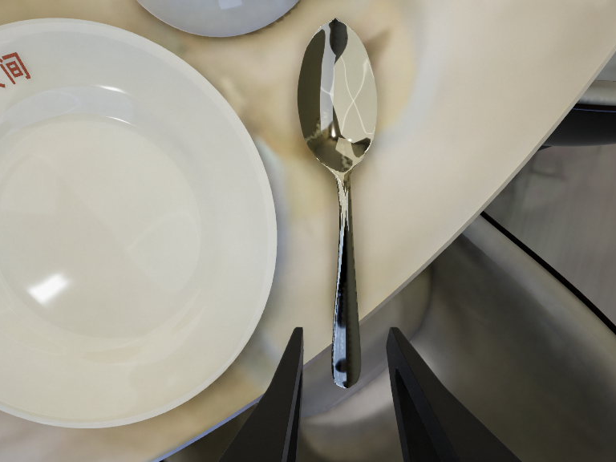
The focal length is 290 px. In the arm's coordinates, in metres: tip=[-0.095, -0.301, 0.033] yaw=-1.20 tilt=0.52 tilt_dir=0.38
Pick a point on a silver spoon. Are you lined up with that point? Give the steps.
Silver spoon: at (330, 103)
Going straight down, the gripper lands at: (338, 303)
Gap right in the picture ≈ -0.005 m
Gap up in the picture ≈ 0.109 m
Picture right, in the arm's axes = (cos(yaw), sin(yaw)) = (cos(-1.20), sin(-1.20)) = (0.362, -0.932)
Picture up, in the arm's axes = (-sin(yaw), cos(yaw)) = (0.932, 0.362)
Move = gap right · picture right + gap up · picture up = -0.005 · (0.362, -0.932) + 0.109 · (0.932, 0.362) = (0.100, 0.044) m
Target = tip + move = (-0.095, -0.301) + (0.100, 0.044) = (0.005, -0.257) m
Distance to move = √(0.100² + 0.044²) = 0.109 m
Lined up (within 0.02 m)? 0.109 ≥ 0.02, so no
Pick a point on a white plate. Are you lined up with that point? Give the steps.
White plate: at (157, 200)
Going straight down, the gripper lands at: (338, 303)
Gap right in the picture ≈ -0.099 m
Gap up in the picture ≈ 0.057 m
Picture right, in the arm's axes = (cos(yaw), sin(yaw)) = (cos(-1.20), sin(-1.20)) = (0.362, -0.932)
Picture up, in the arm's axes = (-sin(yaw), cos(yaw)) = (0.932, 0.362)
Move = gap right · picture right + gap up · picture up = -0.099 · (0.362, -0.932) + 0.057 · (0.932, 0.362) = (0.017, 0.113) m
Target = tip + move = (-0.095, -0.301) + (0.017, 0.113) = (-0.078, -0.188) m
Distance to move = √(0.017² + 0.113²) = 0.114 m
Lined up (within 0.02 m)? 0.114 ≥ 0.02, so no
